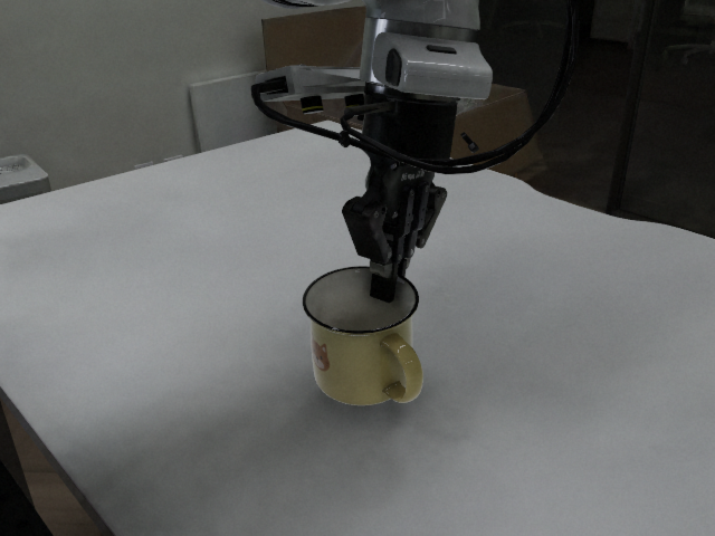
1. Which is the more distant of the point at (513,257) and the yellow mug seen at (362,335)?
point at (513,257)
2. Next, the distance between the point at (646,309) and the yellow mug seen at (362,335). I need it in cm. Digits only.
38.4
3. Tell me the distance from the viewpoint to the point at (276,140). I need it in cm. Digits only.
128.8
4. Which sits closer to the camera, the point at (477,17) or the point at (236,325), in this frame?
point at (477,17)
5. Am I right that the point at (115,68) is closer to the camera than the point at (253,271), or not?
no
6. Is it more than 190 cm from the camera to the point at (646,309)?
no
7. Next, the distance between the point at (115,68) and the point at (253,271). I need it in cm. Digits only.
159.6
